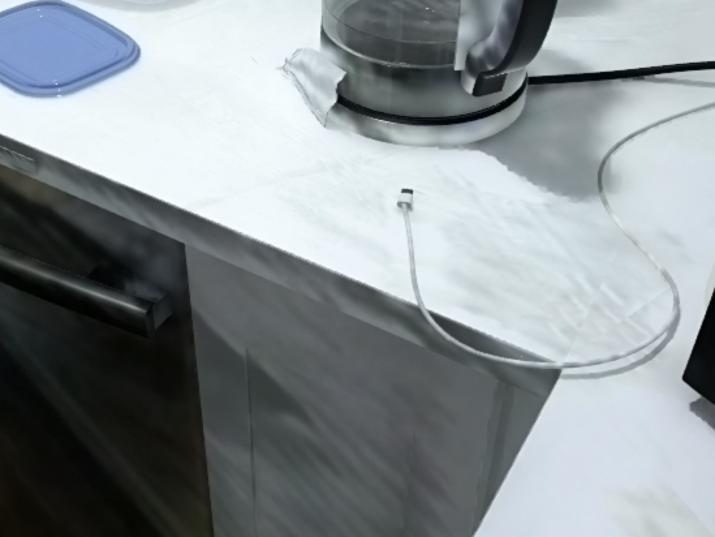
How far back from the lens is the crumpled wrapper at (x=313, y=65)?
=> 67.7 cm
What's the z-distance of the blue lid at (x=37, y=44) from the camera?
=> 74.7 cm
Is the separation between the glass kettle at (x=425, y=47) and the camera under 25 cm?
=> no
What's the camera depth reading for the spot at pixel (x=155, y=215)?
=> 61.0 cm
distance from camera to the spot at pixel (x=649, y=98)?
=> 70.9 cm
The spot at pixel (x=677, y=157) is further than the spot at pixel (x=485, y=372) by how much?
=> 11.4 cm
